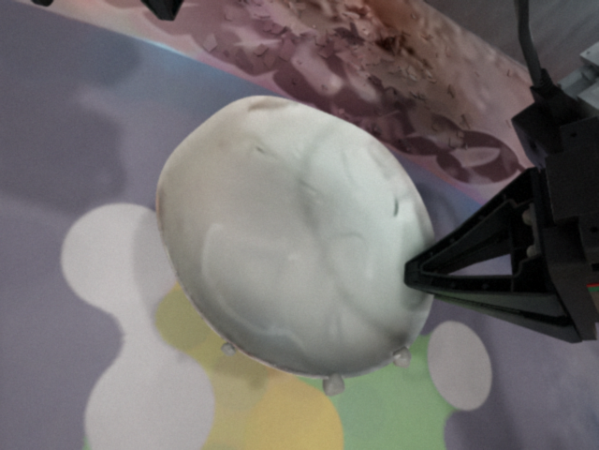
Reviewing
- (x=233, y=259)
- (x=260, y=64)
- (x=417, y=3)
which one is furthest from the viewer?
(x=417, y=3)

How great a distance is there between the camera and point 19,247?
0.24 metres

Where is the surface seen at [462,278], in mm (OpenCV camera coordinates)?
(80, 26, 207)

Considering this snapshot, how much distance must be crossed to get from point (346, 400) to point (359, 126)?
23.8 cm

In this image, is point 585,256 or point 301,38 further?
point 301,38

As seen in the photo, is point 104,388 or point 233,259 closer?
point 233,259

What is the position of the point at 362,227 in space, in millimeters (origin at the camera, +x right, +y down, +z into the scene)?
(36, 1, 238)

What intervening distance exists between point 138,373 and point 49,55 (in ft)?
0.71

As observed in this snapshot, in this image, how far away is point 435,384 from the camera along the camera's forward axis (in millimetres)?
327

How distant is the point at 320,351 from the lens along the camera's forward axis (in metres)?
0.20

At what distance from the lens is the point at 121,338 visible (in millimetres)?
242

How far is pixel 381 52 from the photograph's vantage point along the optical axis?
0.45 meters

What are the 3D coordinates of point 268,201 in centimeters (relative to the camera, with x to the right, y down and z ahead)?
(-1.7, -1.3, 22.3)

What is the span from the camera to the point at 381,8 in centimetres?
47.9

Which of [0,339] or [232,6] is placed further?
[232,6]

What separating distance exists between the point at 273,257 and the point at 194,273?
0.04 meters

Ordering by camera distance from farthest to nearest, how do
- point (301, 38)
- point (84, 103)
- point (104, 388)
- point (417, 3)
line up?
1. point (417, 3)
2. point (301, 38)
3. point (84, 103)
4. point (104, 388)

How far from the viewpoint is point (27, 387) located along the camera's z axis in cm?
21.5

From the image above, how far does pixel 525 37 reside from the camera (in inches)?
7.52

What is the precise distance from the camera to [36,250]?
240 millimetres

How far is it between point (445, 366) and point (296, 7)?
1.141 ft

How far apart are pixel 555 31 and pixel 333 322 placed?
53.9 cm

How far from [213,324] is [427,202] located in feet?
0.92
